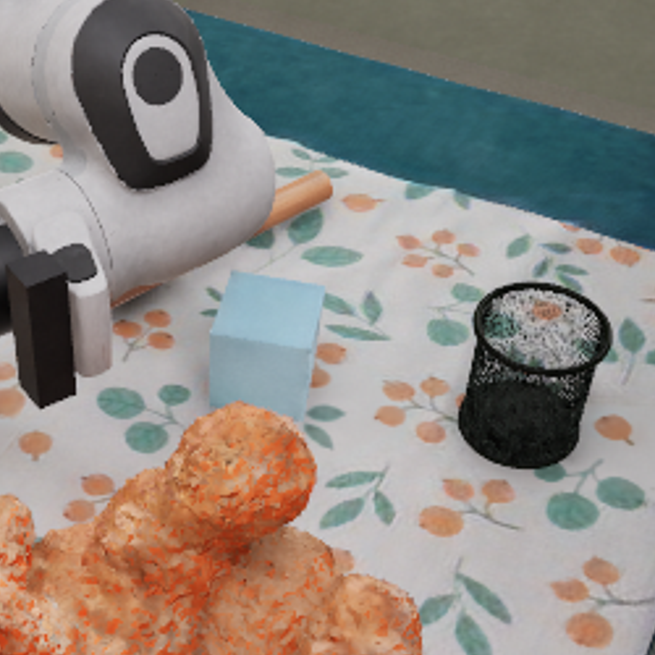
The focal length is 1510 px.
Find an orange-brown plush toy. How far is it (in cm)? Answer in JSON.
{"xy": [218, 590], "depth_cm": 85.0}
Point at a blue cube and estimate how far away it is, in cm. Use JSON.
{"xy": [281, 323], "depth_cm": 104.6}
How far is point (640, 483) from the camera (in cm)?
103.2
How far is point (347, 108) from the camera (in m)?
1.339
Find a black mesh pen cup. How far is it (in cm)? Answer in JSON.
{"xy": [541, 430], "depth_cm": 101.7}
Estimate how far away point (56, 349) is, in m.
0.857
